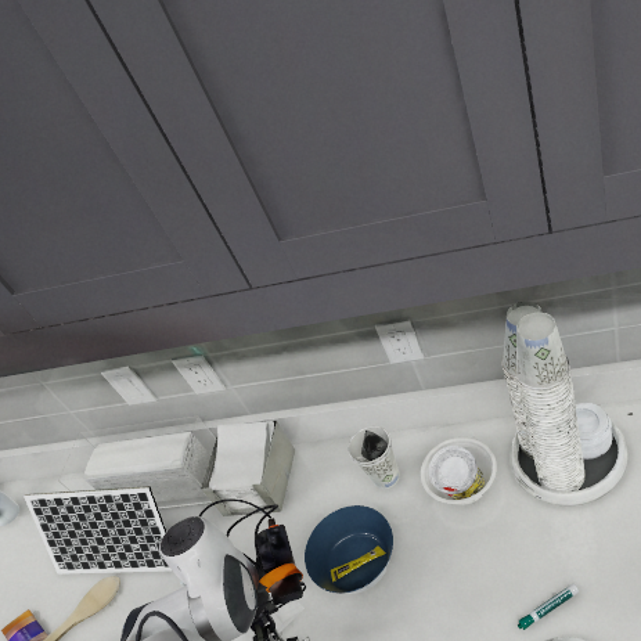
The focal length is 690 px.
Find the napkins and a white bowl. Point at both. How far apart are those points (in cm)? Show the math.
Napkins: at (236, 465), depth ≈ 147.8 cm
White bowl: at (467, 443), depth ≈ 142.0 cm
Offset in the image plane ≈ 49.5 cm
Depth offset = 147.8 - 142.0 = 5.8 cm
Total distance = sqrt(offset in the image plane^2 + depth offset^2) = sqrt(49.5^2 + 5.8^2) = 49.8 cm
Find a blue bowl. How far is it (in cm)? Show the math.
Position in the image: (346, 546)
Opposite edges: (348, 506), (348, 593)
Span in the image = 593 - 506 = 87 px
True span ≈ 16.2 cm
Depth = focal length * true span / span in the image = 690 * 16.2 / 87 = 128.5 cm
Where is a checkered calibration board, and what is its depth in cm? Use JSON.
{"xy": [64, 524], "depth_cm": 146.3}
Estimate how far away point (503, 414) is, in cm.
149.0
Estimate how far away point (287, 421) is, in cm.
153.9
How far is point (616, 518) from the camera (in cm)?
127.2
